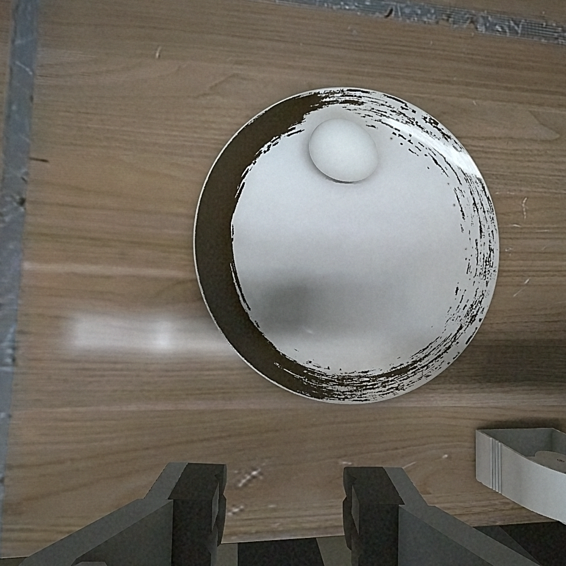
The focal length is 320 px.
Prompt: Give me the range from the camera to the surface at (530, 431). Give it in metres. Use a full sentence.
Response: In camera coordinates, the surface at (530, 431) has a depth of 0.292 m.

Prompt: How far is the plate at (371, 312) to the surface at (25, 145)? Give it in metres. Use a full sentence.
Response: The actual distance between the plate at (371, 312) and the surface at (25, 145) is close to 0.307 m.

Prompt: How far is the plate at (371, 312) from me, looking through this camera? Give it in metres. Use a full sentence.
Response: The distance from the camera to the plate at (371, 312) is 0.274 m.

Prompt: Work out how far the white egg at (335, 145) is from the camera's viewpoint. Give it in metres. Use a full sentence.
Response: By my estimate, the white egg at (335, 145) is 0.231 m from the camera.

Prompt: The surface at (290, 65) is how far from the camera? Give it in metres. Use a full sentence.
Response: Looking through the camera, the surface at (290, 65) is about 0.273 m away.

Prompt: The surface at (530, 431) is how far from the white egg at (335, 145)? Give it in metres. Use a full sentence.
Response: Measured point to point, the white egg at (335, 145) and the surface at (530, 431) are 0.311 m apart.

Prompt: Find the distance between the surface at (167, 113) and the camera. Give it in metres. Use a full sentence.
Response: Measured from the camera, the surface at (167, 113) is 0.259 m away.

Prompt: How far is the surface at (360, 346) from where the picture was taken? Give it in metres. Use a full sentence.
Response: Along the camera's viewing axis, the surface at (360, 346) is 0.272 m out.

